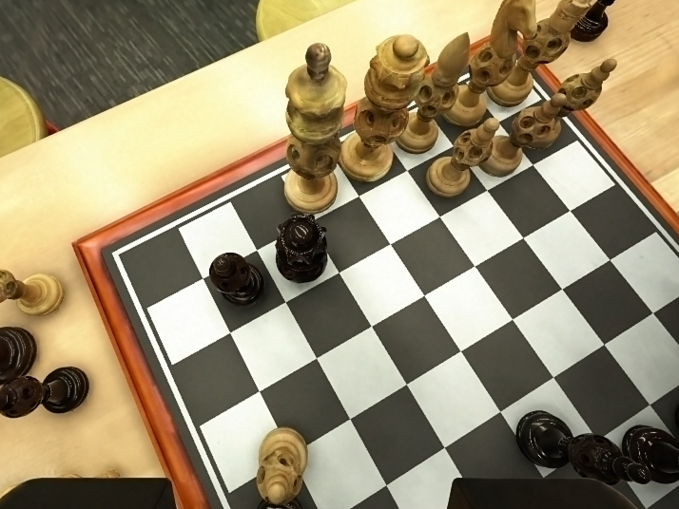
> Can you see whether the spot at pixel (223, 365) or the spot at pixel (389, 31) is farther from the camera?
the spot at pixel (389, 31)
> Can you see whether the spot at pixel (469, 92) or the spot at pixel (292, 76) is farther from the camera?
the spot at pixel (469, 92)
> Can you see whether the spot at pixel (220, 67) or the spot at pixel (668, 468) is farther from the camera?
the spot at pixel (220, 67)
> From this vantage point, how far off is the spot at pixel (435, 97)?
around 8.6 in
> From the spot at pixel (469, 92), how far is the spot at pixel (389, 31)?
around 4.3 in
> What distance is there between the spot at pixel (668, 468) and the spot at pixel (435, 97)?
around 9.2 in
